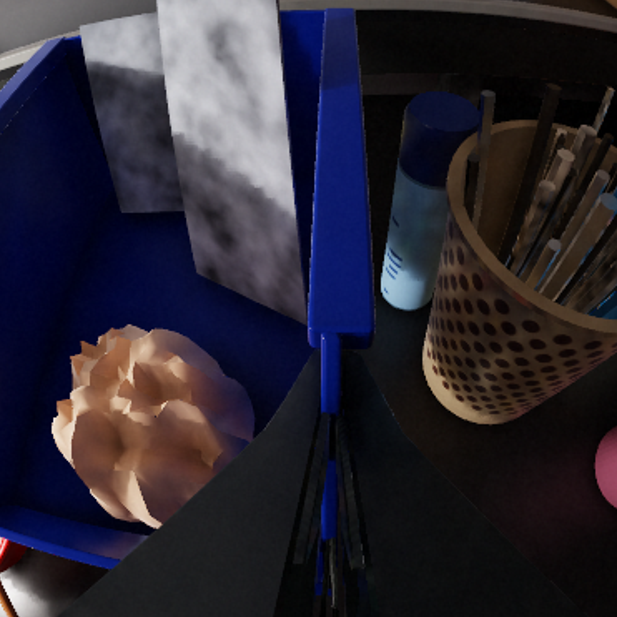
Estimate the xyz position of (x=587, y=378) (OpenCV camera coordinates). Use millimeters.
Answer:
(185, 50, 260)

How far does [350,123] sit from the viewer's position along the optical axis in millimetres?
90

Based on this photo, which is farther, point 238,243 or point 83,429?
point 238,243

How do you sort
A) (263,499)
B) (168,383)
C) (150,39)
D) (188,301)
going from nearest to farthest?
(263,499) < (168,383) < (150,39) < (188,301)

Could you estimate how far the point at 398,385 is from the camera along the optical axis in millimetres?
269

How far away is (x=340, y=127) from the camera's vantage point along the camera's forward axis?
0.089 metres

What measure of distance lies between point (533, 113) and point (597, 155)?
336mm

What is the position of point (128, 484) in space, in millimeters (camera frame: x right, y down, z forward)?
(-42, 42, 96)

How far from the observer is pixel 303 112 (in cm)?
16.1

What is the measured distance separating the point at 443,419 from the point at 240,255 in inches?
6.91

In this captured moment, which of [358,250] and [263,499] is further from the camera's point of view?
[358,250]

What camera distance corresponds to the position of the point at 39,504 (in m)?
0.120

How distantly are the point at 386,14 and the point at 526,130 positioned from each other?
0.302 feet

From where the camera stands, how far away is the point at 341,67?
0.337 feet

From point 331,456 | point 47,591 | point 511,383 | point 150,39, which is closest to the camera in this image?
point 331,456

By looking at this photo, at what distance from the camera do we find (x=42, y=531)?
0.099m

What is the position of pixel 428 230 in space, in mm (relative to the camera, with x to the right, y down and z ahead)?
(61, -40, 222)

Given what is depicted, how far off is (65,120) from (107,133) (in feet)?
0.066

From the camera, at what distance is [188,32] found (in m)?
0.099

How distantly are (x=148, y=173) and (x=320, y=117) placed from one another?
94mm

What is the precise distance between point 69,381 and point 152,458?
0.221 feet

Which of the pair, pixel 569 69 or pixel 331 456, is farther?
pixel 569 69

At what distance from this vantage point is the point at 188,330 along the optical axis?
0.152 metres
